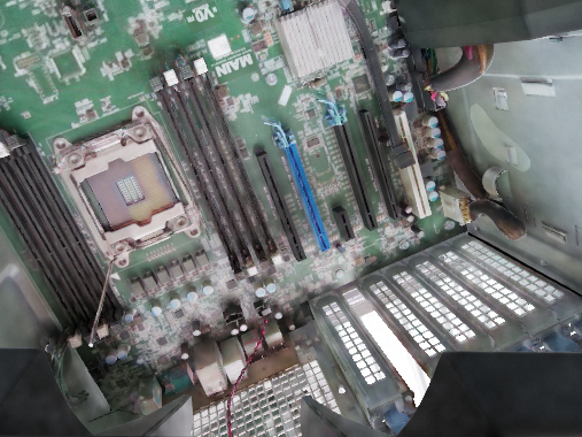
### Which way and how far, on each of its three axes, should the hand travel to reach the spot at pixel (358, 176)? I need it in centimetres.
right 8.2 cm; up 1.8 cm; forward 17.6 cm

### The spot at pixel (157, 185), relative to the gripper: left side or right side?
left

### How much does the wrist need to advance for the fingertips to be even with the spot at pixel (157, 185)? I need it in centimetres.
about 15.7 cm

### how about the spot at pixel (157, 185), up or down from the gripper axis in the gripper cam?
up

